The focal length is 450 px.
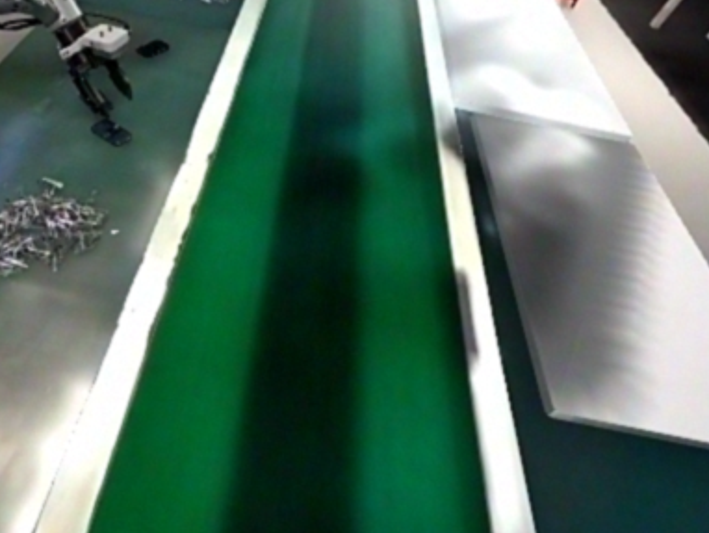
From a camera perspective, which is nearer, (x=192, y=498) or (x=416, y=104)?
(x=192, y=498)

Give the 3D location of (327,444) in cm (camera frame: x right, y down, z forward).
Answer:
(-4.3, 19.8, 51.9)

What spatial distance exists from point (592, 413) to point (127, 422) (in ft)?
1.82

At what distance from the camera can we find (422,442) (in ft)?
1.84

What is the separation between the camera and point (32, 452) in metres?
0.40

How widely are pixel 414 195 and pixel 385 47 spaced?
1.690ft

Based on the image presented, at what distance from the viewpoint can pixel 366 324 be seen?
63.4cm

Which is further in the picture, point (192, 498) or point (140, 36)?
point (140, 36)

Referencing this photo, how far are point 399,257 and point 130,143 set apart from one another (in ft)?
1.57

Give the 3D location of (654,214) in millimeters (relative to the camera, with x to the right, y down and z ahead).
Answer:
(497, -98, 958)

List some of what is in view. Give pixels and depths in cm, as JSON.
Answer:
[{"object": "green conveyor belt", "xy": [312, 463], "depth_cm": 50.1}]

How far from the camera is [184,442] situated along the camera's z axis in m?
0.46

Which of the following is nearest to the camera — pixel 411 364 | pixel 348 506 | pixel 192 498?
pixel 192 498

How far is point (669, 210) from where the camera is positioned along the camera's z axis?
0.98 meters

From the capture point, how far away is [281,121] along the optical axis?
0.84 m

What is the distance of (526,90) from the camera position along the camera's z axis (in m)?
1.12

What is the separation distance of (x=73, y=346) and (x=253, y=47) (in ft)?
2.57

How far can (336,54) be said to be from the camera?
1052 mm
